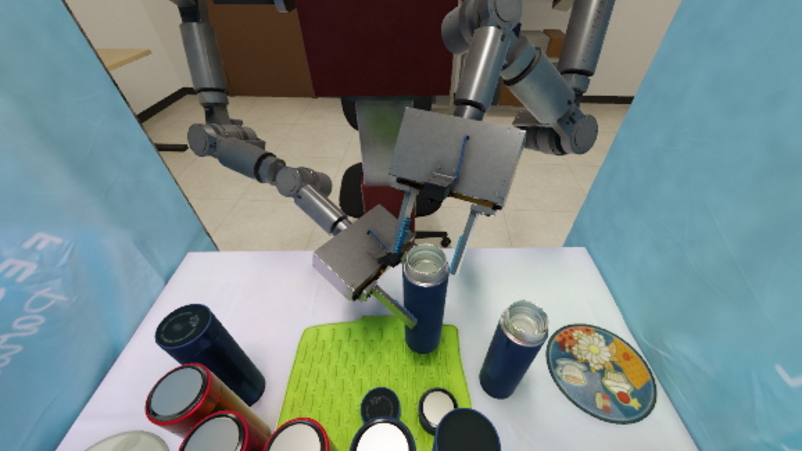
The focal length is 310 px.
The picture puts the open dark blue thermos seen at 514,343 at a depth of 40 centimeters.
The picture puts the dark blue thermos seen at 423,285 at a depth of 40 centimeters.
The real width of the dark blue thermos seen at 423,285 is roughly 6 centimeters.
